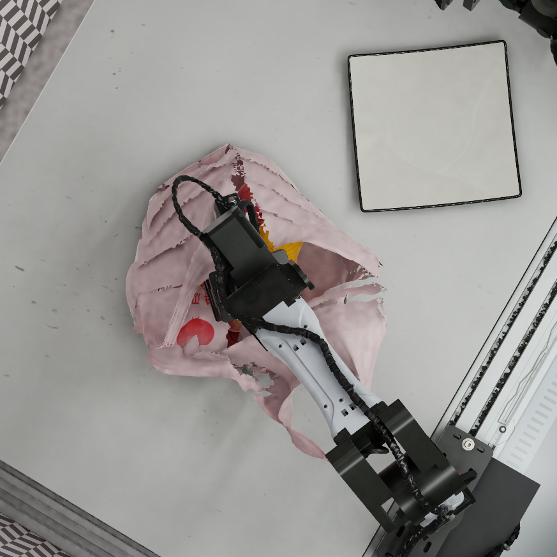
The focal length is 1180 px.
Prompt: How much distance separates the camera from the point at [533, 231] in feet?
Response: Approx. 5.2 ft

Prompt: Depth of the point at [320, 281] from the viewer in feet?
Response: Approx. 5.2 ft

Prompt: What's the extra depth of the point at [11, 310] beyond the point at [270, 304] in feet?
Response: Approx. 1.2 ft

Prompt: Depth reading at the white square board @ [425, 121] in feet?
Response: Approx. 5.3 ft

